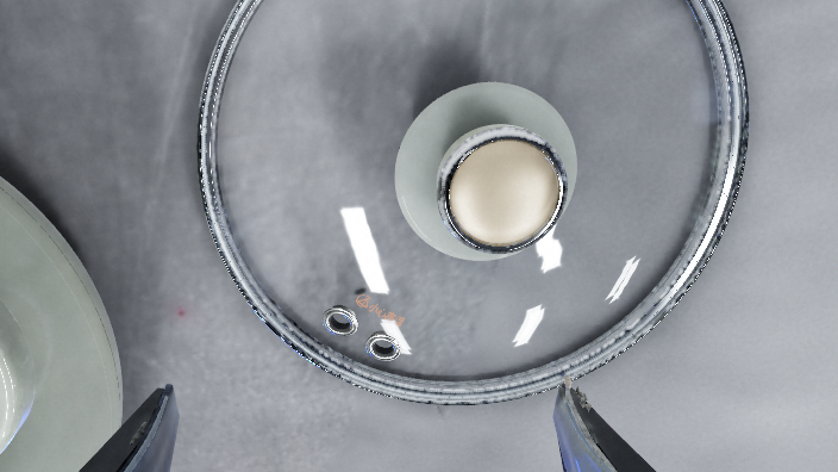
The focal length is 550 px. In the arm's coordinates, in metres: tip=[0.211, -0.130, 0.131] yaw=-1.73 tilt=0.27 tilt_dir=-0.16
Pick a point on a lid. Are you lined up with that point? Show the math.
Lid: at (469, 167)
Going straight down, the gripper lands at: (356, 248)
Offset right in the picture ≈ 0.037 m
Offset up in the picture ≈ 0.041 m
Picture right, in the arm's axes = (cos(yaw), sin(yaw)) = (cos(-1.73), sin(-1.73)) = (-0.159, -0.987)
Picture up, in the arm's axes = (-sin(yaw), cos(yaw)) = (0.987, -0.159)
Move = offset right * picture right + offset up * picture up = 0.037 * (-0.159, -0.987) + 0.041 * (0.987, -0.159) = (0.035, -0.043) m
Target = tip + move = (0.211, -0.130) + (0.035, -0.043) = (0.246, -0.173) m
Length of the move = sqrt(0.035^2 + (-0.043)^2) = 0.055 m
Lined up (within 0.02 m)? 0.055 >= 0.02, so no
